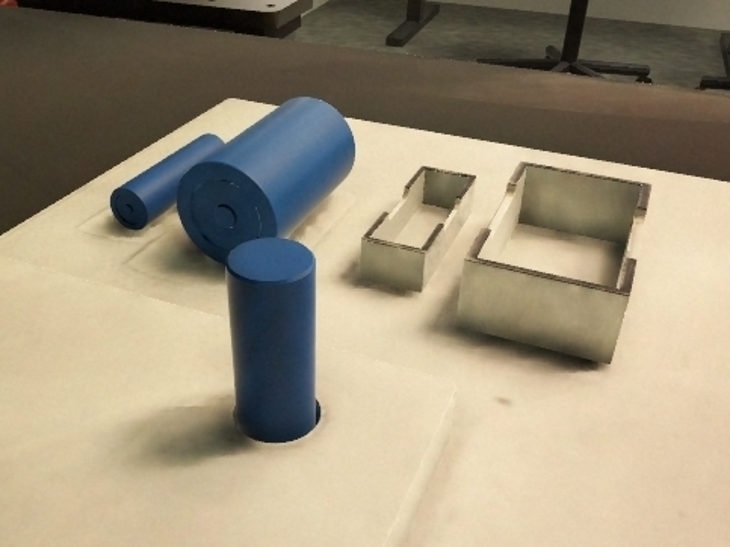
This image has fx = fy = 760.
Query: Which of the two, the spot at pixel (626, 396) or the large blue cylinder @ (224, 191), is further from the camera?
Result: large blue cylinder @ (224, 191)
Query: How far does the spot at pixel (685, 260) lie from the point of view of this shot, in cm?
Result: 23.3
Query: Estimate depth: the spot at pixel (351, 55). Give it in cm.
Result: 42.8
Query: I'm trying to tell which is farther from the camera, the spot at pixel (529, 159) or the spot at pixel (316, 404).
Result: spot at pixel (529, 159)
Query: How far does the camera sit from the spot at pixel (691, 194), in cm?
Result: 27.3
